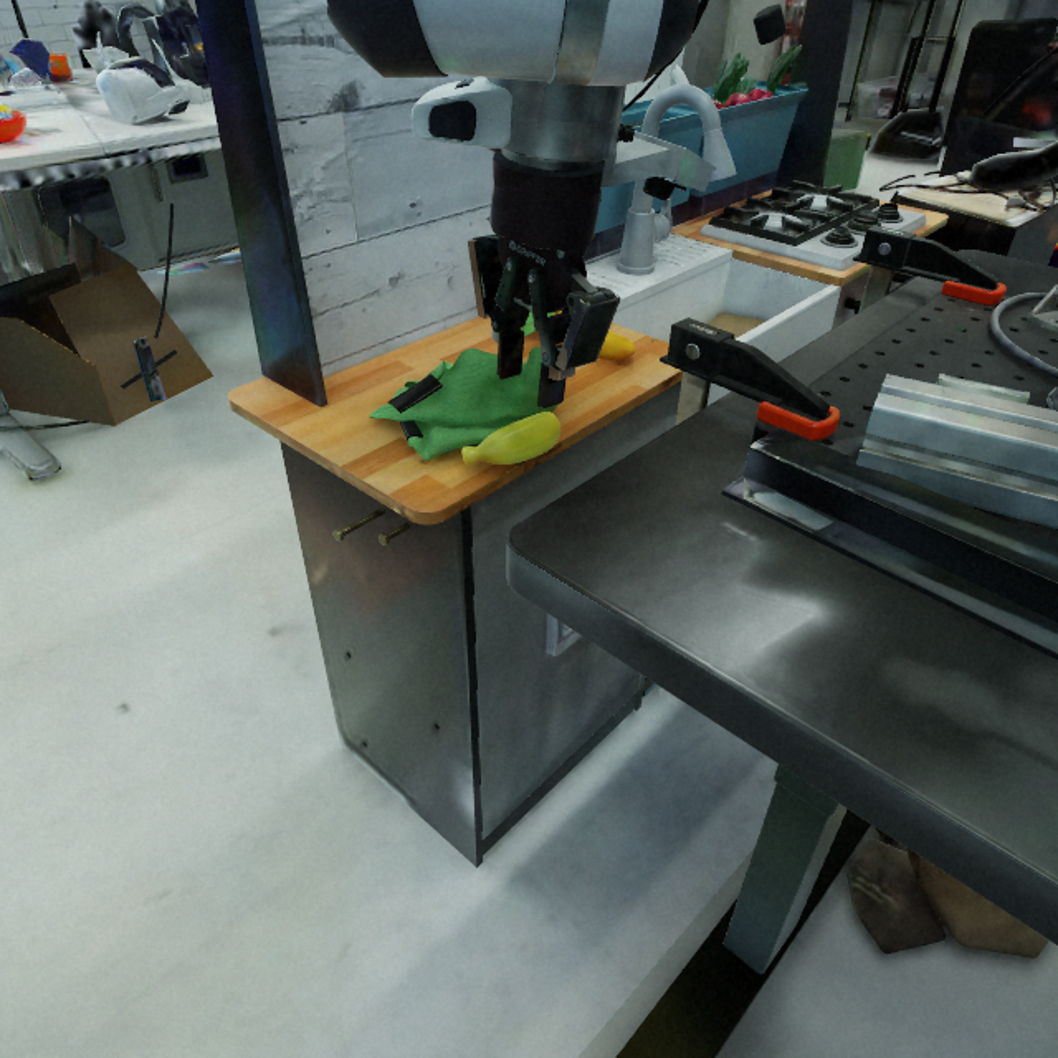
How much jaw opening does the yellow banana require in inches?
About 1.3in.
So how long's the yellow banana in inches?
About 3.5in.
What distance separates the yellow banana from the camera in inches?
About 26.1in.
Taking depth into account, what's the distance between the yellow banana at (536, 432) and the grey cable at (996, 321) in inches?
About 13.3in.
